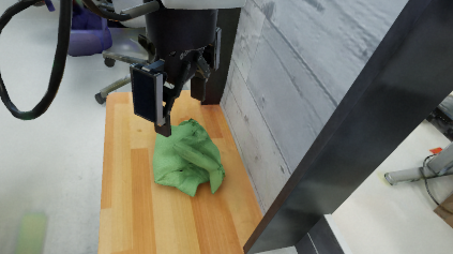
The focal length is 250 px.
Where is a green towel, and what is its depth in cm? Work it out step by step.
Location: (172, 167)
Opposite edges: (181, 122), (192, 197)
Apparent size = sqrt((192 - 181)**2 + (197 - 122)**2) = 76 px
Real size ~ 13.3 cm
Distance = focal length * real size / apparent size = 250 * 13.3 / 76 = 43.8 cm
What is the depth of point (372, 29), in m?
0.192
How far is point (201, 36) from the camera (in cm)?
25.4
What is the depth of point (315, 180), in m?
0.236
